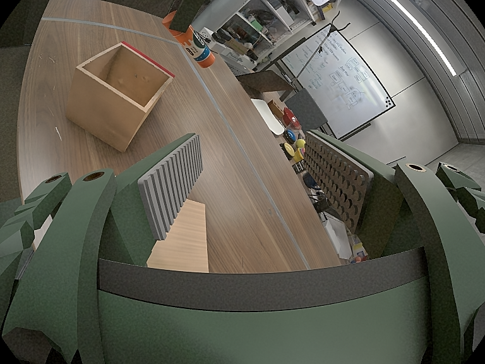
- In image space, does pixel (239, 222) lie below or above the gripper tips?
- Below.
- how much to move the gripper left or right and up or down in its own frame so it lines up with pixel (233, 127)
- Left by 40 millimeters, then down by 51 millimeters.
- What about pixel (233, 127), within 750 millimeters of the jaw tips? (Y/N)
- Y.
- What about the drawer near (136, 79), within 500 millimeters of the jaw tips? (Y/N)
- Y.
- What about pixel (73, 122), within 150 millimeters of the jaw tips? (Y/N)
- N.
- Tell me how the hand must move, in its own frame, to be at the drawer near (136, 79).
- Left by 186 millimeters, then up by 77 millimeters, then forward by 192 millimeters.
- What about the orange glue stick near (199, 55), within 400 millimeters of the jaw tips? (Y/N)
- Y.
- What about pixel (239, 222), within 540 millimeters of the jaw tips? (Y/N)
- Y.
